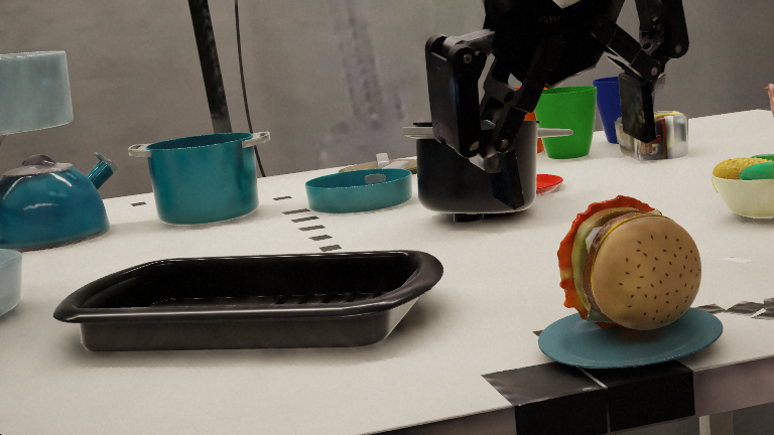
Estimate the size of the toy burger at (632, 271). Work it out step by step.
Actual size: about 7.7 cm
Edges: (567, 232), (690, 306)
Size in the image = sqrt((690 - 567)^2 + (306 - 232)^2) = 144 px
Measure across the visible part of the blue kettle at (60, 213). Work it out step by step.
Actual size: about 7.6 cm
Edges: (50, 173), (68, 245)
Size in the image = sqrt((68 - 50)^2 + (245 - 173)^2) = 74 px
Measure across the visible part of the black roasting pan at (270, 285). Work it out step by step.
Actual size: about 23.7 cm
Edges: (55, 309), (419, 296)
Size in the image = sqrt((419 - 55)^2 + (309 - 296)^2) = 364 px
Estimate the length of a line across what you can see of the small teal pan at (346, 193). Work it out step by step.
Actual size: about 10.9 cm
Edges: (307, 201), (412, 180)
Size in the image = sqrt((412 - 307)^2 + (201 - 180)^2) = 107 px
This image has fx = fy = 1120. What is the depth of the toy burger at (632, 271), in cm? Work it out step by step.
Distance = focal length * actual size / size in the image = 1120 * 7.7 / 144 = 59.9 cm
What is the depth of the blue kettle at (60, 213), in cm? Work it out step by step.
Distance = focal length * actual size / size in the image = 1120 * 7.6 / 74 = 115.0 cm
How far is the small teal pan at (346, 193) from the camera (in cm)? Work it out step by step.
Distance = focal length * actual size / size in the image = 1120 * 10.9 / 107 = 114.1 cm
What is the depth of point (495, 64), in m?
0.59
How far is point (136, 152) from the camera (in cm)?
114.8
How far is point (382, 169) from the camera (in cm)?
121.4
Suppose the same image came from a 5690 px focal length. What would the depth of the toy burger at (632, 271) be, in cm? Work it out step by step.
Distance = focal length * actual size / size in the image = 5690 * 7.7 / 144 = 304.3 cm
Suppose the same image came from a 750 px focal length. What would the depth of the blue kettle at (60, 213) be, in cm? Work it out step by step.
Distance = focal length * actual size / size in the image = 750 * 7.6 / 74 = 77.0 cm
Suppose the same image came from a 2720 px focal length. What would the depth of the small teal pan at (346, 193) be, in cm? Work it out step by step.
Distance = focal length * actual size / size in the image = 2720 * 10.9 / 107 = 277.1 cm
